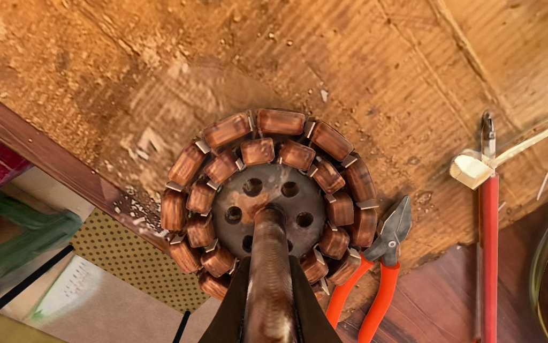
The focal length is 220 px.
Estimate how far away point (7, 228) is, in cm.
87.8
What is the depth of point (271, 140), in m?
0.115
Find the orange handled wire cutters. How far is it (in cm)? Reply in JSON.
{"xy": [394, 224], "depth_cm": 17.9}
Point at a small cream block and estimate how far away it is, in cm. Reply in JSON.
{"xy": [470, 165], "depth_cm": 16.2}
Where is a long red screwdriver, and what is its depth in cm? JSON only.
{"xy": [488, 296], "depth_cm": 20.6}
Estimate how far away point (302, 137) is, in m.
0.123
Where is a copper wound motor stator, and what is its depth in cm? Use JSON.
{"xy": [208, 217], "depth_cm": 13.0}
